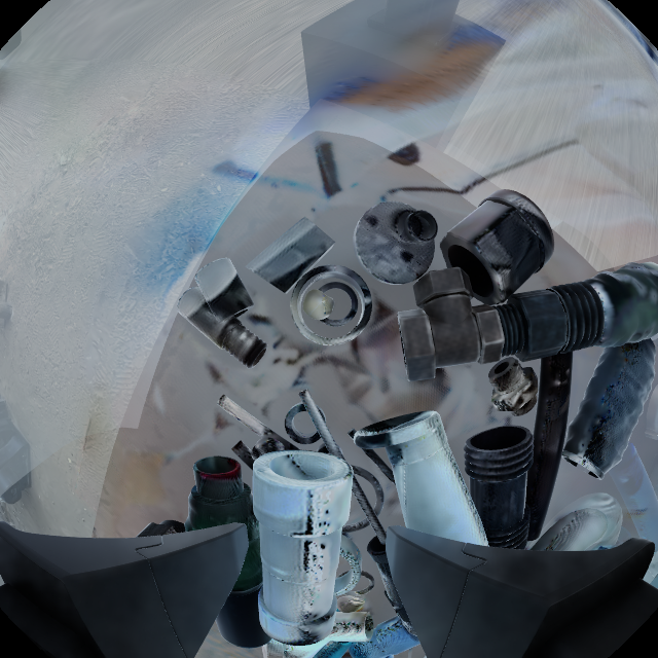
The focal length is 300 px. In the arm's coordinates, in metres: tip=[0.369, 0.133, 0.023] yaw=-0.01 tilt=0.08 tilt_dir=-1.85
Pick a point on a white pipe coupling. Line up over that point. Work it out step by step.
White pipe coupling: pixel (302, 542)
Going straight down, the gripper lands at: (317, 525)
Gap right in the picture: about -0.005 m
Gap up in the picture: about -0.009 m
Picture right, in the arm's axes = (cos(yaw), sin(yaw)) = (cos(-0.01), sin(-0.01)) = (1.000, -0.010)
Picture up, in the arm's axes = (-sin(yaw), cos(yaw)) = (0.010, 1.000)
Move = gap right * picture right + gap up * picture up = -0.005 * (1.000, -0.010) + (-0.009) * (0.010, 1.000) = (-0.005, -0.009) m
New position = tip + move = (0.369, 0.133) + (-0.005, -0.009) = (0.364, 0.124) m
Length of the move = sqrt((-0.005)^2 + (-0.009)^2) = 0.010 m
Lined up already (within 0.02 m)? 0.010 < 0.02, so yes
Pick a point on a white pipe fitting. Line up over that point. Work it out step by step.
White pipe fitting: pixel (415, 453)
Going straight down, the gripper lands at: (317, 525)
Gap right in the picture: about 0.038 m
Gap up in the picture: about 0.022 m
Picture right, in the arm's axes = (cos(yaw), sin(yaw)) = (cos(-0.01), sin(-0.01)) = (1.000, -0.010)
Picture up, in the arm's axes = (-sin(yaw), cos(yaw)) = (0.010, 1.000)
Move = gap right * picture right + gap up * picture up = 0.038 * (1.000, -0.010) + 0.022 * (0.010, 1.000) = (0.038, 0.022) m
New position = tip + move = (0.369, 0.133) + (0.038, 0.022) = (0.407, 0.155) m
Length of the move = sqrt(0.038^2 + 0.022^2) = 0.044 m
Lined up already (within 0.02 m)? 0.044 >= 0.02, so no
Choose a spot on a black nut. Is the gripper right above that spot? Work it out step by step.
Black nut: pixel (520, 245)
Going straight down, the gripper lands at: (317, 525)
Gap right in the picture: about 0.083 m
Gap up in the picture: about 0.105 m
Picture right, in the arm's axes = (cos(yaw), sin(yaw)) = (cos(-0.01), sin(-0.01)) = (1.000, -0.010)
Picture up, in the arm's axes = (-sin(yaw), cos(yaw)) = (0.010, 1.000)
Move = gap right * picture right + gap up * picture up = 0.083 * (1.000, -0.010) + 0.105 * (0.010, 1.000) = (0.084, 0.104) m
New position = tip + move = (0.369, 0.133) + (0.084, 0.104) = (0.453, 0.237) m
Length of the move = sqrt(0.084^2 + 0.104^2) = 0.134 m
Lined up (within 0.02 m)? 0.134 >= 0.02, so no
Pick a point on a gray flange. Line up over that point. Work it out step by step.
Gray flange: pixel (403, 244)
Going straight down, the gripper lands at: (317, 525)
Gap right in the picture: about 0.036 m
Gap up in the picture: about 0.107 m
Picture right, in the arm's axes = (cos(yaw), sin(yaw)) = (cos(-0.01), sin(-0.01)) = (1.000, -0.010)
Picture up, in the arm's axes = (-sin(yaw), cos(yaw)) = (0.010, 1.000)
Move = gap right * picture right + gap up * picture up = 0.036 * (1.000, -0.010) + 0.107 * (0.010, 1.000) = (0.037, 0.107) m
New position = tip + move = (0.369, 0.133) + (0.037, 0.107) = (0.406, 0.240) m
Length of the move = sqrt(0.037^2 + 0.107^2) = 0.113 m
Lined up already (within 0.02 m)? 0.113 >= 0.02, so no
